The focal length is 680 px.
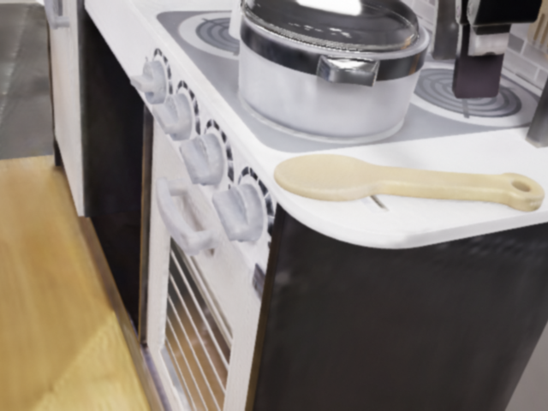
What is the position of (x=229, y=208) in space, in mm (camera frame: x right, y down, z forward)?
(-29, 2, 449)

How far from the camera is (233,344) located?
1.763 ft

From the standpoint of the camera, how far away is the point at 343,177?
1.237 ft

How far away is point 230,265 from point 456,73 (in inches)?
9.93

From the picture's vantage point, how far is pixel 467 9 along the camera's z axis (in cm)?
30.4

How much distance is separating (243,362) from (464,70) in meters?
0.293

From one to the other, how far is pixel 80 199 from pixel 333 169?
0.745m

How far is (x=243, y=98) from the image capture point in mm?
455

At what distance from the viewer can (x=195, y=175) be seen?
19.26 inches

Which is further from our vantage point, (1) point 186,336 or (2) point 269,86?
(1) point 186,336

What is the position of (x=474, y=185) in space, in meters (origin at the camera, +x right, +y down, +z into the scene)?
(0.115, -0.011, 0.386)

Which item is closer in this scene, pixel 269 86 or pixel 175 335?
pixel 269 86

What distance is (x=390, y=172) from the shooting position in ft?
1.270

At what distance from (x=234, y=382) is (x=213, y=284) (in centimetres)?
8.1

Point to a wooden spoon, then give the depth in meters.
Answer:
[355, 181], 0.374 meters

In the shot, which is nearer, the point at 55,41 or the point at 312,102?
the point at 312,102

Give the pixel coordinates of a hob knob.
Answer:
(209, 159)

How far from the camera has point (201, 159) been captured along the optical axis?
0.500m

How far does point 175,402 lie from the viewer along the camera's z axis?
740 millimetres
